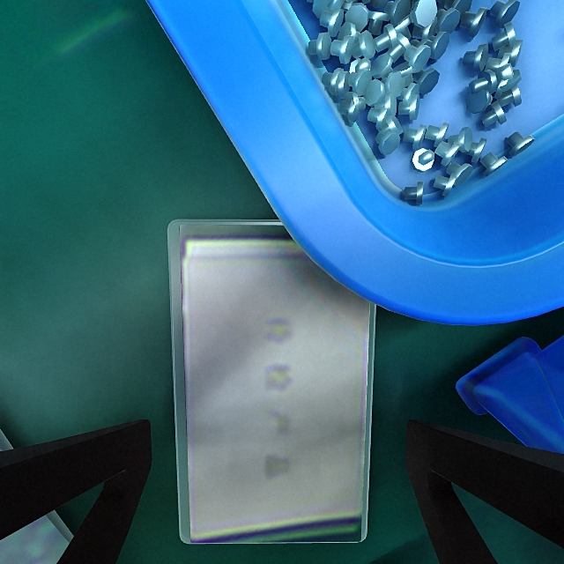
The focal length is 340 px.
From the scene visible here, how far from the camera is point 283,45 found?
0.07 meters

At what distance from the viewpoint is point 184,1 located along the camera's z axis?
62mm

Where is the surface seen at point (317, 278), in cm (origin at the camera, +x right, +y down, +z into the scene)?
(1.0, -0.1, 9.7)

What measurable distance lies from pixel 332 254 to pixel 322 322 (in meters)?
0.04

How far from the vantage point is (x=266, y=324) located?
0.10 metres

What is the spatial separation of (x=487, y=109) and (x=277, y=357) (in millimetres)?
89

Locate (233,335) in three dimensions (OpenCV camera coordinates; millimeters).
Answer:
(-14, 15, 99)

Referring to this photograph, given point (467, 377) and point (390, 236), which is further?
point (467, 377)

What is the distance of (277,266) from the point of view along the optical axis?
0.10 m

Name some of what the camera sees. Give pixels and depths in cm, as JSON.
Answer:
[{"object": "rivet", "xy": [515, 141], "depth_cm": 9.1}, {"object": "white label card", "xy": [300, 437], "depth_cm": 10.4}]

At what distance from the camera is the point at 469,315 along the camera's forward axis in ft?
0.23

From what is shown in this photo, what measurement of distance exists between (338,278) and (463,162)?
56 millimetres

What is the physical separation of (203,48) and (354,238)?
0.04 m

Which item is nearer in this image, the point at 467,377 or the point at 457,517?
the point at 457,517

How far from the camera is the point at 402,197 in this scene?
95mm

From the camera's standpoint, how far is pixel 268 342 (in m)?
0.10

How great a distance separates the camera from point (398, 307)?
7.0 centimetres
